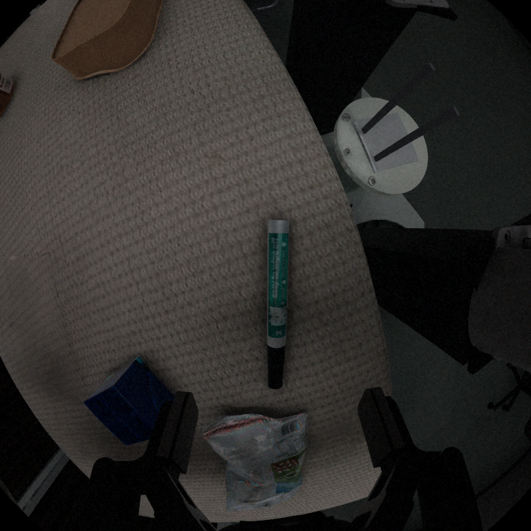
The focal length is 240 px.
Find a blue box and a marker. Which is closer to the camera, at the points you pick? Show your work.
Blue box: at (128, 399), depth ≈ 15.7 cm
Marker: at (281, 284), depth ≈ 17.9 cm
Depths: 15.7 < 17.9
Answer: blue box
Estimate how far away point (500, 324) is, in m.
0.152
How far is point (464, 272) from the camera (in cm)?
19.7
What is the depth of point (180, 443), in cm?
7.6
